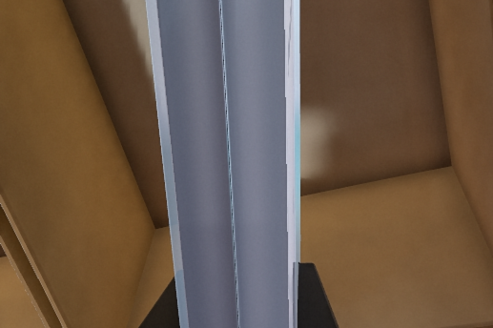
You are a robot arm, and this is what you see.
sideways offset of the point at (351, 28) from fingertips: Right: 2.2cm
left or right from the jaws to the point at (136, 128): Left
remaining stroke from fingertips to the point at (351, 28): 12.0cm
